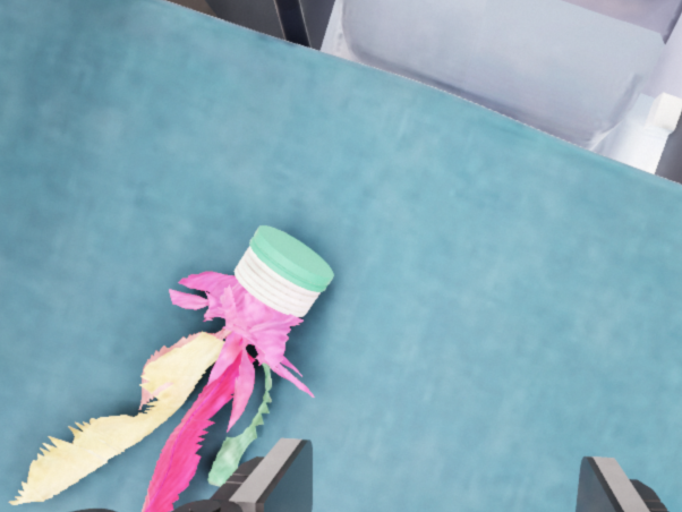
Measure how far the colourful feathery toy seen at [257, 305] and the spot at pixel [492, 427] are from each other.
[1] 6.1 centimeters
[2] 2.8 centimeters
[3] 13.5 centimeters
[3]
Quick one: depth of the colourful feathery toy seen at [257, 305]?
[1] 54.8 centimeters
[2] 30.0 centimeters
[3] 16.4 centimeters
[2]
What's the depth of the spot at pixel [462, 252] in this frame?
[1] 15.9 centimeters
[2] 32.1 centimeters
[2]
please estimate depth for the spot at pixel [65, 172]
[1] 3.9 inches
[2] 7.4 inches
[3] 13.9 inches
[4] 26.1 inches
[3]
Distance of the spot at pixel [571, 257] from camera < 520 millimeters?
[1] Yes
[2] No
[1]
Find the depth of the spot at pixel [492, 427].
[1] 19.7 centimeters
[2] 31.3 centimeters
[2]
